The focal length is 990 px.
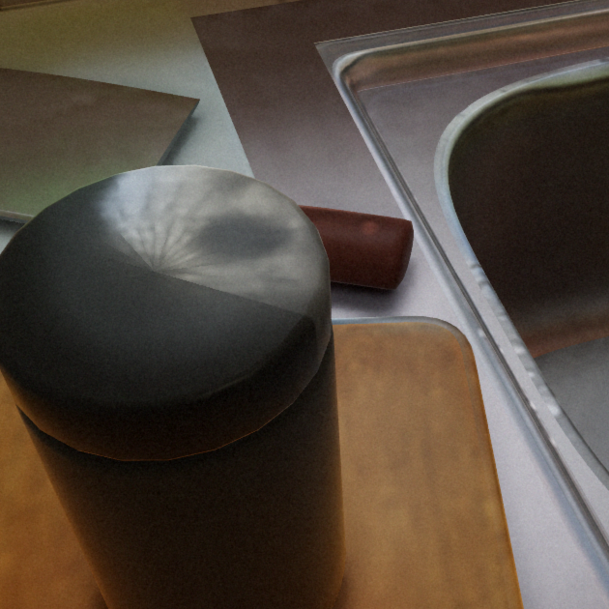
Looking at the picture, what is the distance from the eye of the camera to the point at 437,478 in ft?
0.851

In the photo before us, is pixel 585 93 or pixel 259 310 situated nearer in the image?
pixel 259 310

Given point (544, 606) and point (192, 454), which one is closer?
point (192, 454)

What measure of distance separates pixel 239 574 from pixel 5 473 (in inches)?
4.05

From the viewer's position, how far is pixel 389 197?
390 mm

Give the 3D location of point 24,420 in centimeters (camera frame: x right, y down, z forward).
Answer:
(-4.9, 2.0, 17.0)

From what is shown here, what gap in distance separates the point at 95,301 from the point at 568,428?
0.208 metres

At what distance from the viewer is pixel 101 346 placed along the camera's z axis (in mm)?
157

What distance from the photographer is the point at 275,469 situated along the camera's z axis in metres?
0.171

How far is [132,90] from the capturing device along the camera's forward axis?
0.437 meters

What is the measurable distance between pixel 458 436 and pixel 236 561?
4.00 inches

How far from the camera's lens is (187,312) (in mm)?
161

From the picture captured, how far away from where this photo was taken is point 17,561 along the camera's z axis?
0.245 m

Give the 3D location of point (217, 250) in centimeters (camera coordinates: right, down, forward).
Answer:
(-1.5, -0.9, 17.1)

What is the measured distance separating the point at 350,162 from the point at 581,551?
190 millimetres

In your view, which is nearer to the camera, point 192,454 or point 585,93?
point 192,454

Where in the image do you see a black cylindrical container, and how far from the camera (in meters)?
(223, 341), 0.156 meters

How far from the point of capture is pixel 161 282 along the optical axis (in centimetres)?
16.6
